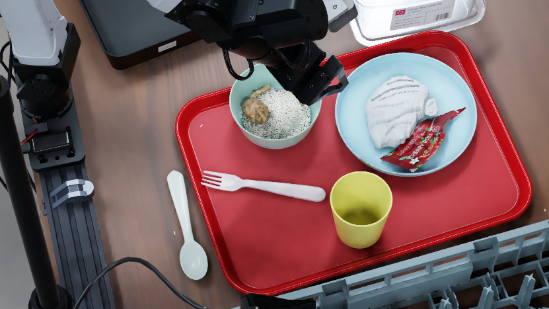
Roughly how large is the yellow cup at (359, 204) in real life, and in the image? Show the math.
Real span ≈ 9.8 cm
Endpoints: (346, 244), (370, 172)
Span in pixels = √((370 - 346)² + (244 - 172)²) = 76 px
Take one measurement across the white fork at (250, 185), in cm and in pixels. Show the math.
Real span ≈ 16.0 cm
Endpoints: (202, 178), (325, 196)
Span in pixels = √((325 - 202)² + (196 - 178)²) = 124 px
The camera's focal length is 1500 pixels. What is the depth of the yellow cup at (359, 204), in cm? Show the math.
Distance from the camera = focal length × real span / span in pixels = 1500 × 9.8 / 76 = 193.4 cm
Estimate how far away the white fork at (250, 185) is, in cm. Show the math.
Distance from the camera = focal length × real span / span in pixels = 1500 × 16.0 / 124 = 193.5 cm
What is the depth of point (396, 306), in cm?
184.1
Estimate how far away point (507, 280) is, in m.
1.87
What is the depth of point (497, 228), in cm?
190.4
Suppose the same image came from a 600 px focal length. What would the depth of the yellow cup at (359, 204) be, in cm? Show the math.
Distance from the camera = focal length × real span / span in pixels = 600 × 9.8 / 76 = 77.4 cm
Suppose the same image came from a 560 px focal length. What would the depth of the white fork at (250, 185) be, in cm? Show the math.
Distance from the camera = focal length × real span / span in pixels = 560 × 16.0 / 124 = 72.3 cm
